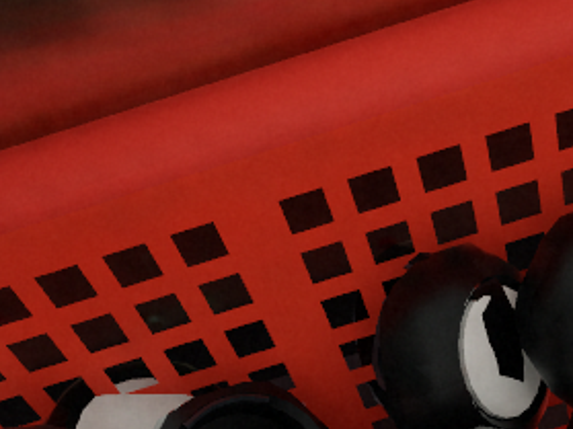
For this image, determine the depth of the spot at pixel (337, 237). In cm, please.
About 11.7 cm
What is the true 3D distance from the spot at pixel (337, 237) to the spot at pixel (255, 191)? In cm, please.
About 1.3 cm
So how far away from us is the spot at pixel (397, 126) in this picture? In cm, please.
About 10.8 cm
What is the distance between the camera and the spot at pixel (498, 253)? In cm, please.
About 12.0 cm
Depth to the spot at pixel (415, 391), please. In cm, please.
About 10.7 cm
Could you estimate how far the spot at pixel (255, 191) is from the camera? In cm, please.
About 11.3 cm
Can you measure the spot at pixel (397, 126) to the spot at pixel (294, 276)? In cm, please.
About 2.6 cm
Check whether the distance from the camera to the spot at pixel (294, 276) exceeds 7 cm.
Yep
